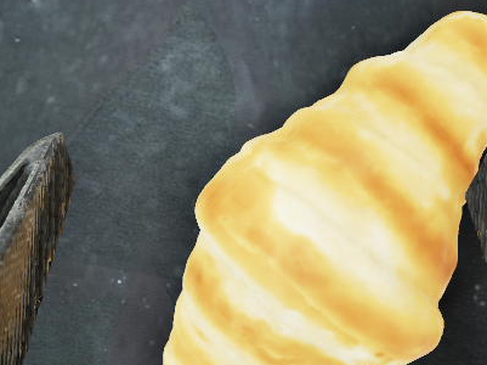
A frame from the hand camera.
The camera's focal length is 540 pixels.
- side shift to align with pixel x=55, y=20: 0.067 meters left
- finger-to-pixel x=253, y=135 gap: 0.060 meters
